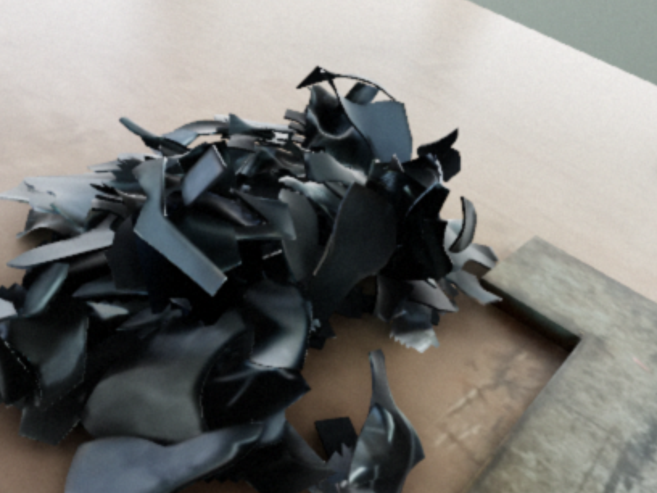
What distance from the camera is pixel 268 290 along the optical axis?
12.61 inches

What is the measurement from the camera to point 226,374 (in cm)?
29.6

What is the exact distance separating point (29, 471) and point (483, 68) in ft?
2.648

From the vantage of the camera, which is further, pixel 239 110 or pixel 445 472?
pixel 239 110

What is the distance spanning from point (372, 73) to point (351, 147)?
1.173 ft

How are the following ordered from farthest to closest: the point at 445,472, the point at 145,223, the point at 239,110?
the point at 239,110 > the point at 445,472 > the point at 145,223

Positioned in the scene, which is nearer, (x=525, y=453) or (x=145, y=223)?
(x=145, y=223)

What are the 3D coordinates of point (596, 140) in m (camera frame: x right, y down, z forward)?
(0.316, -0.123, 0.807)

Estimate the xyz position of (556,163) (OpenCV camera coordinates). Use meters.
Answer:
(0.236, -0.085, 0.709)

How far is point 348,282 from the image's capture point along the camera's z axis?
338 millimetres

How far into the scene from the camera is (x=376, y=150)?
17.71 inches

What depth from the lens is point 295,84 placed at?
0.696m

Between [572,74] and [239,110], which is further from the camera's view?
[572,74]

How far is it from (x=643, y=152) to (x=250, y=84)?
478 millimetres

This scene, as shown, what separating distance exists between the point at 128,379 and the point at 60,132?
26.6 cm

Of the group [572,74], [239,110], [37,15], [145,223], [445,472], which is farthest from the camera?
[572,74]

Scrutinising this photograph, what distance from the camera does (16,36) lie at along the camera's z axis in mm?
615

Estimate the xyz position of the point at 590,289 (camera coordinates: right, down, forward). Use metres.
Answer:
(0.185, 0.030, 0.476)

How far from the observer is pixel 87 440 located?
0.287 metres

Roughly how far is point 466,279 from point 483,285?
21mm

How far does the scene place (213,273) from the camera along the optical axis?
27.5cm

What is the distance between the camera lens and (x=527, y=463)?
12.48 inches

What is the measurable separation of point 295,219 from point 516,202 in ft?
1.053
